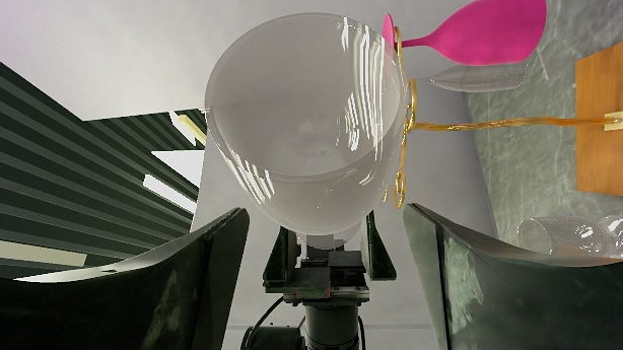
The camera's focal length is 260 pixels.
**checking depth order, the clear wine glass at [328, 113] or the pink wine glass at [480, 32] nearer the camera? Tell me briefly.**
The clear wine glass, I think.

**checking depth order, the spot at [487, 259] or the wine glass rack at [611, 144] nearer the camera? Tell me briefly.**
The spot at [487, 259], I think.

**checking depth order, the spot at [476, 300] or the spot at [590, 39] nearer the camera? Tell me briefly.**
The spot at [476, 300], I think.

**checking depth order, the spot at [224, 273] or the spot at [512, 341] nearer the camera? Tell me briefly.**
The spot at [512, 341], I think.

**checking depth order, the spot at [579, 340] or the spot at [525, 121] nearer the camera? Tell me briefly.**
The spot at [579, 340], I think.

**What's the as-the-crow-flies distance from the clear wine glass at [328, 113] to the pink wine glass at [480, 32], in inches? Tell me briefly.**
10.8 inches or so.

